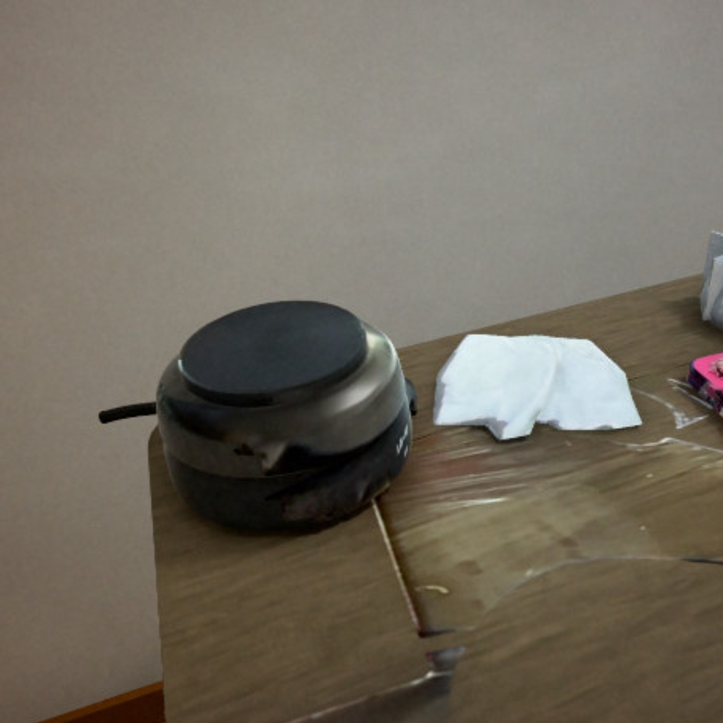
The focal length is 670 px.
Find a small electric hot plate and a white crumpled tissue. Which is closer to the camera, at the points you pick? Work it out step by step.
Small electric hot plate: pixel (231, 411), depth ≈ 33.6 cm
White crumpled tissue: pixel (561, 375), depth ≈ 45.5 cm
Compare the depths: 33.6 < 45.5
Closer to the camera: small electric hot plate
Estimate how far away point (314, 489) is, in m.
0.34
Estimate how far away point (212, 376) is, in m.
0.35
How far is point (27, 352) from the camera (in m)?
0.71
